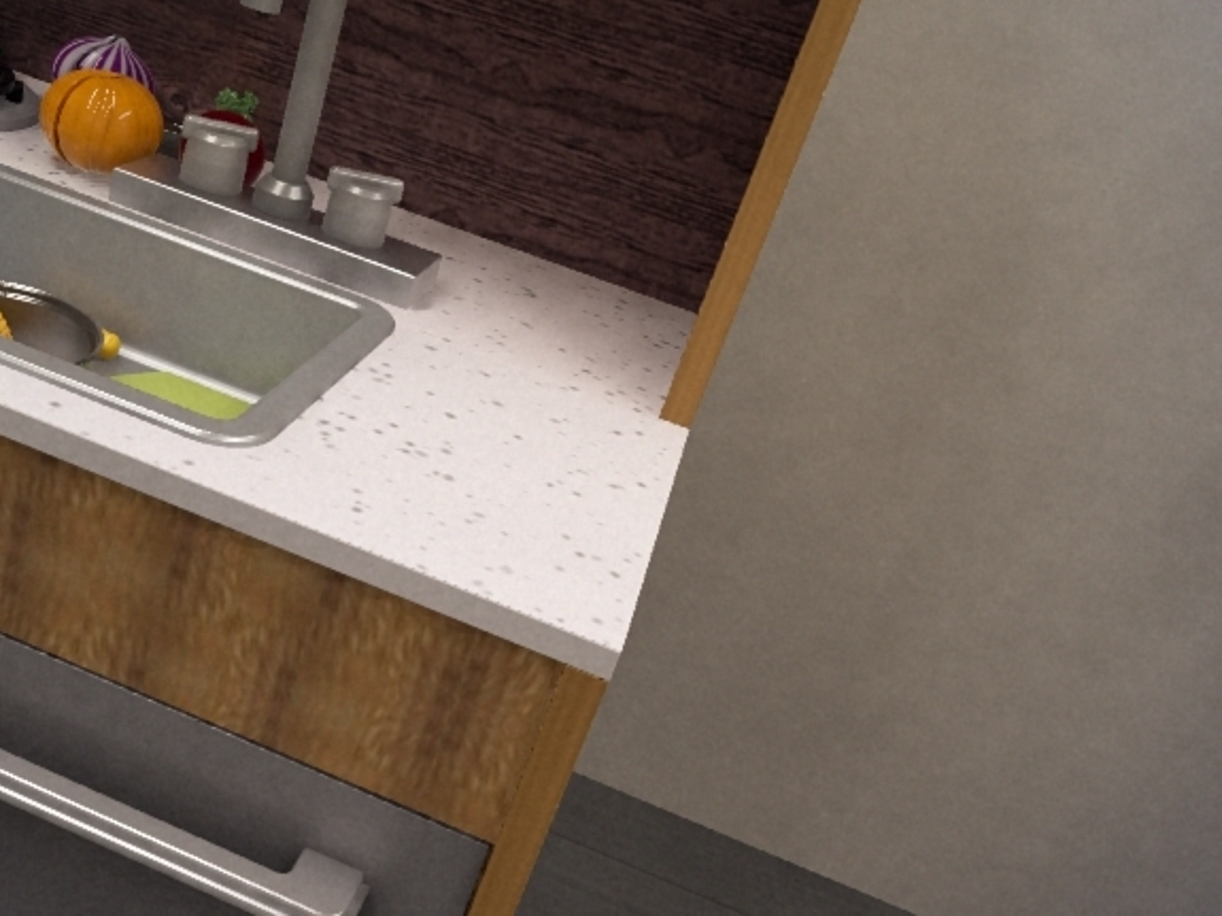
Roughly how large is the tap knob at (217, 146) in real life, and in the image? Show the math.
Physical size ~ 3.7 cm
Endpoints: (207, 192), (223, 121)
Size in pixels = sqrt((223 - 207)**2 + (192 - 121)**2) = 73 px
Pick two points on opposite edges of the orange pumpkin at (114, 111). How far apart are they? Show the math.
Physical size ~ 6.0 cm
Endpoints: (47, 142), (152, 94)
Size in pixels = sqrt((152 - 47)**2 + (142 - 94)**2) = 115 px
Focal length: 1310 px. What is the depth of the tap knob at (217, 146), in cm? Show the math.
Distance = focal length * physical size / size in pixels = 1310 * 3.7 / 73 = 66.4 cm
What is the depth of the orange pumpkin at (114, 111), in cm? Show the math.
Distance = focal length * physical size / size in pixels = 1310 * 6.0 / 115 = 68.3 cm
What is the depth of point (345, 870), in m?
0.481
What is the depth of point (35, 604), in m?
0.483
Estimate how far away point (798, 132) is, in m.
0.542
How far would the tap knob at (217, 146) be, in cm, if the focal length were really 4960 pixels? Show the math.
Distance = focal length * physical size / size in pixels = 4960 * 3.7 / 73 = 251.4 cm
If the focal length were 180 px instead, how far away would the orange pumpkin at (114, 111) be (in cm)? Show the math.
Distance = focal length * physical size / size in pixels = 180 * 6.0 / 115 = 9.4 cm
